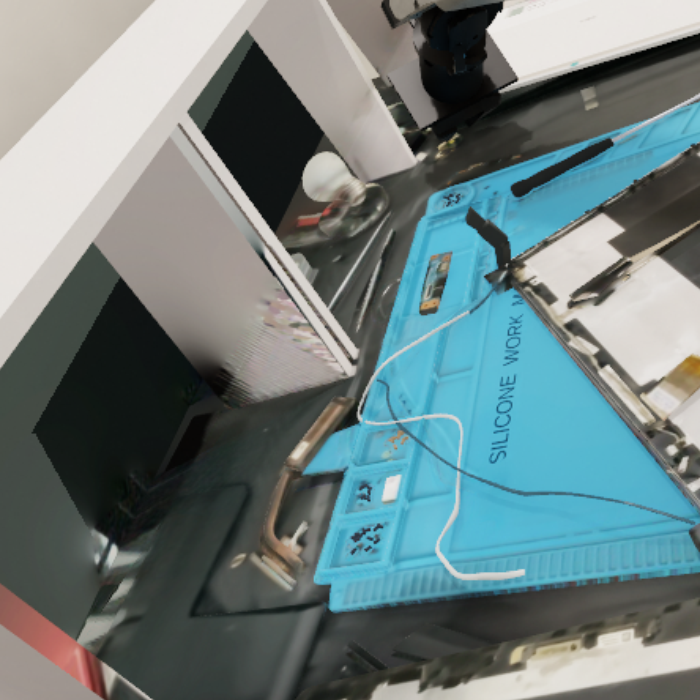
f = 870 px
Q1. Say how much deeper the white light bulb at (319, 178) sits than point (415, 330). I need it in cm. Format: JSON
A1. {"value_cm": 20.5}

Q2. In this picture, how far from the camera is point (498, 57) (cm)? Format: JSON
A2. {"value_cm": 79.2}

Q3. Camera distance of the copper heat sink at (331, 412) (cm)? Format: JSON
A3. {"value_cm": 64.8}

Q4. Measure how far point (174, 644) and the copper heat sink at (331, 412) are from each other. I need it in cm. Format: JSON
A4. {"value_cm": 18.9}

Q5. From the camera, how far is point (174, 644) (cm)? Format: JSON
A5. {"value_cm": 56.6}

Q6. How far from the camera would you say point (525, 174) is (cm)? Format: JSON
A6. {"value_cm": 77.3}

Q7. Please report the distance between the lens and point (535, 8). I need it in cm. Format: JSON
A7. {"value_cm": 97.7}

